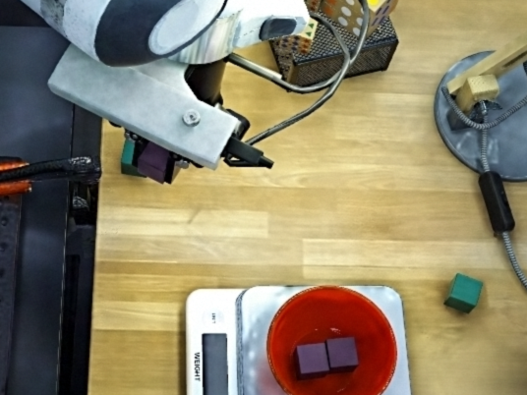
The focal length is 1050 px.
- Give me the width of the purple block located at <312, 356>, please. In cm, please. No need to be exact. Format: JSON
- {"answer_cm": 3}
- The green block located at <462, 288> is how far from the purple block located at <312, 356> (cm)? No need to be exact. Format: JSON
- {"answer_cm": 17}
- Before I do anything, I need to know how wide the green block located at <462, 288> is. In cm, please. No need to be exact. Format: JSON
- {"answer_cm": 3}
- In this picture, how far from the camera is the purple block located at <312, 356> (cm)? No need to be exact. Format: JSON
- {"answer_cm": 91}
